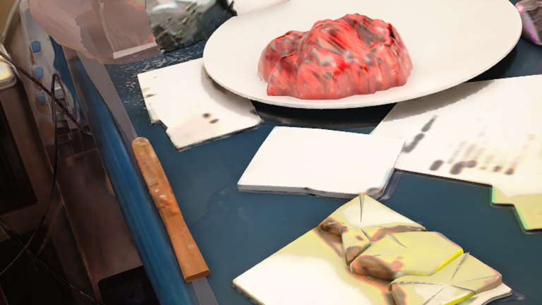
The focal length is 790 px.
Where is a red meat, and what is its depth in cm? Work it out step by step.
Pixel: (369, 45)
Opposite edges: (261, 77), (404, 43)
Span in the image = √((404 - 261)² + (77 - 43)²) = 147 px
Real span ≈ 11.0 cm
Distance = focal length · real span / span in the image = 790 · 11.0 / 147 = 59.1 cm
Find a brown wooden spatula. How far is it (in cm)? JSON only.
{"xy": [184, 246], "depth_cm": 45.4}
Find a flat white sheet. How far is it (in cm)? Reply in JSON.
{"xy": [218, 109], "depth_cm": 59.9}
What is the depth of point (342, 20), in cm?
57.4
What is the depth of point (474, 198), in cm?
45.9
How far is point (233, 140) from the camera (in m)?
0.560
